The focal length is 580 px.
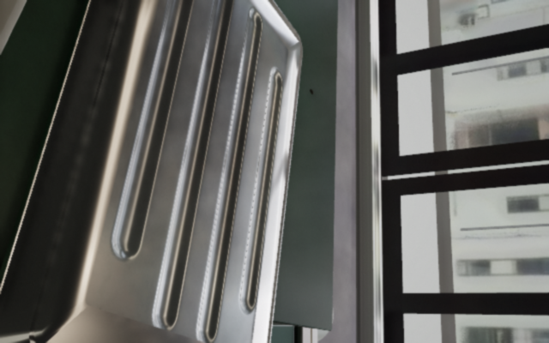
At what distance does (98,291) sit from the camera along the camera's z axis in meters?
0.29

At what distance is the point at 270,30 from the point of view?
0.48m

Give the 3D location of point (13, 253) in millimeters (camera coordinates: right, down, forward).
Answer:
(-117, 37, 259)

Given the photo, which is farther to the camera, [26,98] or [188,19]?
[188,19]

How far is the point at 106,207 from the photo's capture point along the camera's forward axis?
295mm

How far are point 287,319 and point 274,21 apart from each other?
0.25 metres

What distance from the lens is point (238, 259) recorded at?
398mm

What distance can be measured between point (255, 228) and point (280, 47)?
0.16m

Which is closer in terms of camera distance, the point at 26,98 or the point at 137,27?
the point at 26,98

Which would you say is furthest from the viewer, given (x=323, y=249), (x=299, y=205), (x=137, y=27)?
(x=323, y=249)

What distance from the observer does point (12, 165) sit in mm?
266

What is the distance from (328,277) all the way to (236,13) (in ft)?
0.87

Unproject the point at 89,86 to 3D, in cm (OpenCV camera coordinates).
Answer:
(-9.6, -4.4, 30.2)

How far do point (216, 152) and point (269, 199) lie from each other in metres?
0.07

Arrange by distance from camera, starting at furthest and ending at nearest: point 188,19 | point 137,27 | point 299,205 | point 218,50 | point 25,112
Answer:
point 299,205, point 218,50, point 188,19, point 137,27, point 25,112

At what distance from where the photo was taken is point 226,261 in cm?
38.6

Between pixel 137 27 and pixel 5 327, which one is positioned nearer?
pixel 5 327

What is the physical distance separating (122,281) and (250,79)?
0.660 feet

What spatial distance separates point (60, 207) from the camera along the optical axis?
27.5 cm

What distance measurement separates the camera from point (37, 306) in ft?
0.84

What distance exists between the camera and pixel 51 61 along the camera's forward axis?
292mm

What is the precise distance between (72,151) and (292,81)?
0.827 feet

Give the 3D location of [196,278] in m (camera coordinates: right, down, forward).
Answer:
(-0.048, 0.065, 0.355)
